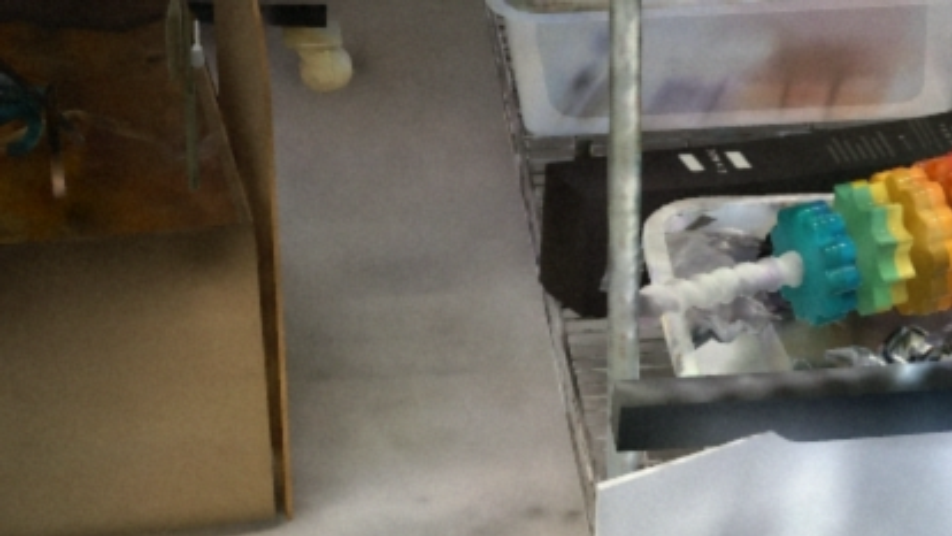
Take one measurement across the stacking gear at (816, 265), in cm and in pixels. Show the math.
Actual size ≈ 10.0 cm
Opposite edges: (800, 205), (831, 321)
Size in pixels = sqrt((831 - 800)^2 + (321 - 205)^2) = 120 px
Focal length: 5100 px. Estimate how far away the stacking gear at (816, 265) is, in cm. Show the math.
Distance from the camera = focal length * actual size / size in pixels = 5100 * 10.0 / 120 = 425.0 cm
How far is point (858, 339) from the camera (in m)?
4.231
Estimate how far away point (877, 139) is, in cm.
445.0
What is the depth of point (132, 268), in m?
4.194
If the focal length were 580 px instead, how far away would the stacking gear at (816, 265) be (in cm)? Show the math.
Distance from the camera = focal length * actual size / size in pixels = 580 * 10.0 / 120 = 48.3 cm
